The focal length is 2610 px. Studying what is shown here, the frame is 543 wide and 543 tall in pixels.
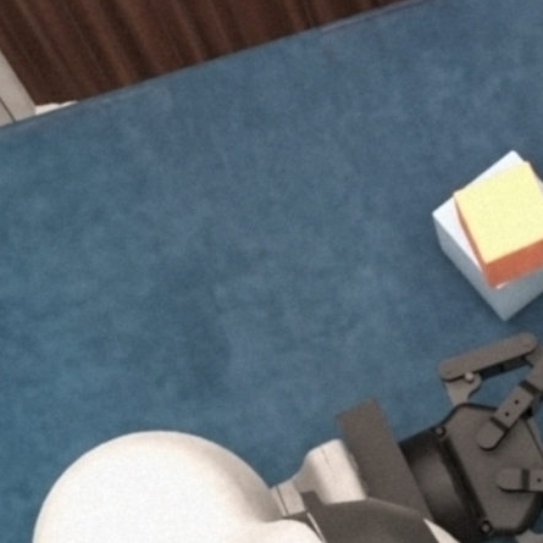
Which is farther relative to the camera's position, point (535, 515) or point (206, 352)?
point (206, 352)

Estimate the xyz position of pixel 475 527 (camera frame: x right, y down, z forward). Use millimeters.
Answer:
(114, 144, 1465)

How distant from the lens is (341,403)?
164.7 centimetres

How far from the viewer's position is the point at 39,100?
244.1 centimetres

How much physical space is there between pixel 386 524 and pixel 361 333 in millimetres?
668

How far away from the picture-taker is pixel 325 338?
5.455 feet

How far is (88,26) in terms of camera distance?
2289mm

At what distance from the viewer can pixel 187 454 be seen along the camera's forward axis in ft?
3.50

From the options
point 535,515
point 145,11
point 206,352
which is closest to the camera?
point 535,515

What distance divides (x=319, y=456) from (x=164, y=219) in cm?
32.7

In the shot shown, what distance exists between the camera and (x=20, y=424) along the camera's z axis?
167.5 cm

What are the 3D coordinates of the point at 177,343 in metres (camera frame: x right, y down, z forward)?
(-0.060, 0.046, 1.677)

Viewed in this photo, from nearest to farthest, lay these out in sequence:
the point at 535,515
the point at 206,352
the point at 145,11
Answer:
the point at 535,515 < the point at 206,352 < the point at 145,11

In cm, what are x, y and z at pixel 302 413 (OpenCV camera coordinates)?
(1.9, 8.9, 164.9)

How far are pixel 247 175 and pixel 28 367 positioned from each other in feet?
0.62

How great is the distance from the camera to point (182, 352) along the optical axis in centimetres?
167.4

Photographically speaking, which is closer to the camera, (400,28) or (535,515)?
(535,515)

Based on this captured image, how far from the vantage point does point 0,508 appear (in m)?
1.66

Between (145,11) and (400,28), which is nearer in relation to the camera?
(400,28)

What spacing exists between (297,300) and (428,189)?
0.367ft

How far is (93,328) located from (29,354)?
0.04 metres

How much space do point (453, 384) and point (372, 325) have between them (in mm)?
159

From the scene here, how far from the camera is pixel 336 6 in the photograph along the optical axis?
2258 mm
